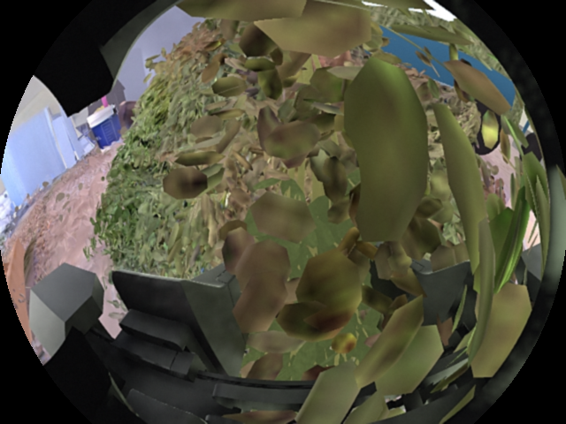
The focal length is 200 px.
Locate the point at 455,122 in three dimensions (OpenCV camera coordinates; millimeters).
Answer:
(23, -12, 17)

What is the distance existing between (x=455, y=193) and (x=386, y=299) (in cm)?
6.5

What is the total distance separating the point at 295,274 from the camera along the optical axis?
93 millimetres

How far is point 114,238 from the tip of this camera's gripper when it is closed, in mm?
527

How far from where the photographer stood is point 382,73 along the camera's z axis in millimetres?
15

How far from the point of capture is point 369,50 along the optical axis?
9.5 cm

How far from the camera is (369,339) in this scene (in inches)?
2.50

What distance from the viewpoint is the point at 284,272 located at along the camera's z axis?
0.052 meters

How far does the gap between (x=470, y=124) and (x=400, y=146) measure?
417 mm

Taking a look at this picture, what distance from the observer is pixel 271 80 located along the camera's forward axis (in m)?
0.068

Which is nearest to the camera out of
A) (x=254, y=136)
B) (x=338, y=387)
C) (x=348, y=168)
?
(x=338, y=387)

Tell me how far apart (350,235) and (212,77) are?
0.104 m

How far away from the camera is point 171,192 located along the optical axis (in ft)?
0.197

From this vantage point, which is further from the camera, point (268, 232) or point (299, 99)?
point (299, 99)

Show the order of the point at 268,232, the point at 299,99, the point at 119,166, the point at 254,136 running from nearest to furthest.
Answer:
1. the point at 268,232
2. the point at 299,99
3. the point at 254,136
4. the point at 119,166

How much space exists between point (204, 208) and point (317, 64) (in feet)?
0.607

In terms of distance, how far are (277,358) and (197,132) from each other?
93 millimetres

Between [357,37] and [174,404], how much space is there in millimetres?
74

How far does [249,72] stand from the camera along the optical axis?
10.8 cm

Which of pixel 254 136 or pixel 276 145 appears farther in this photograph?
pixel 254 136

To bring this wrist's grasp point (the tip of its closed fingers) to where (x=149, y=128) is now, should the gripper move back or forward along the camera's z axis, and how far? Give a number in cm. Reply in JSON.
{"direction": "forward", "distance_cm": 26.4}

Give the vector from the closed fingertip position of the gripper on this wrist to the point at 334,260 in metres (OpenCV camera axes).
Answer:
(-0.008, -0.014, -0.082)

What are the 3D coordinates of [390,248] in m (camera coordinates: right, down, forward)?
(0.038, 0.013, 0.062)

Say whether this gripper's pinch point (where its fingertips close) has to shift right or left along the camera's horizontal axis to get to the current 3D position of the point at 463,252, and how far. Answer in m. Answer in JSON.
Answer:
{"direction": "right", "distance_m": 0.053}

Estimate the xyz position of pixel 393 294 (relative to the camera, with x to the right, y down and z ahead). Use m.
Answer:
(0.047, 0.035, 0.070)

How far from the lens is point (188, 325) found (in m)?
0.042

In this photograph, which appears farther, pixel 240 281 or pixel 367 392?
pixel 240 281
